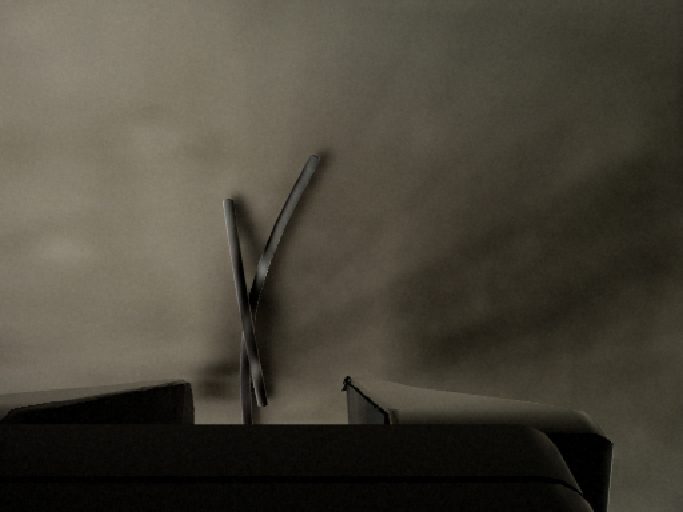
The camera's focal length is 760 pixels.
[request] I'd like to know the distance between point [60, 316] and the dark crossing wires located at [248, 326].
[reply] My estimate is 3.8 centimetres.
[request] Please estimate how far point [6, 211] lies from point [295, 214].
[reply] approx 5.5 centimetres
[request] Calculate the distance from point [494, 282] to point [303, 298].
[reply] Somewhere around 3.7 centimetres.
